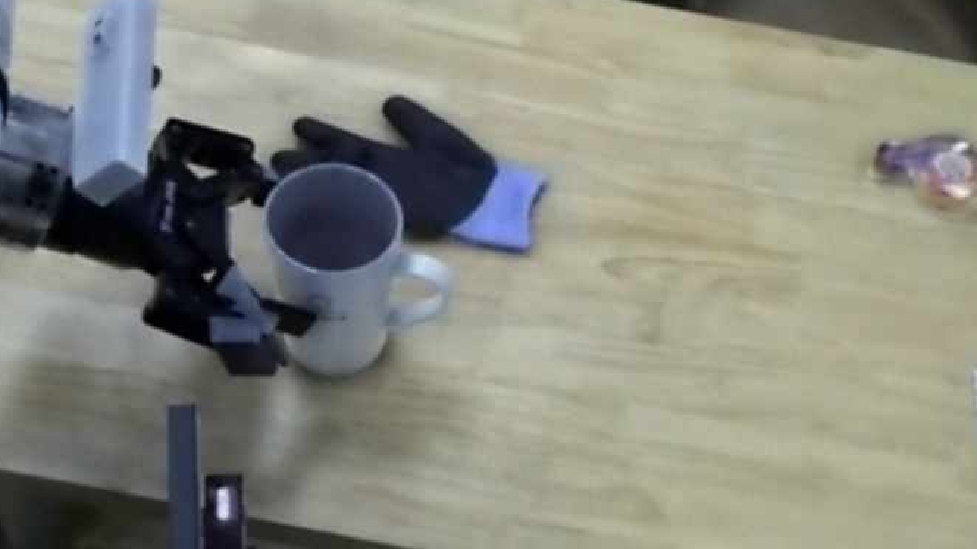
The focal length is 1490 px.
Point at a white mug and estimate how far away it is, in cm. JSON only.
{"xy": [351, 260], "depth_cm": 99.0}
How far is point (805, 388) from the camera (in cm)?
102.2
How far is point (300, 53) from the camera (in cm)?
113.4
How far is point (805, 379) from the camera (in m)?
1.02
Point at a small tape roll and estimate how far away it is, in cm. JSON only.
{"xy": [960, 151], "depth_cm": 111.2}
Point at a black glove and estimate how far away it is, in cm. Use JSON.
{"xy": [447, 179], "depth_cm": 106.3}
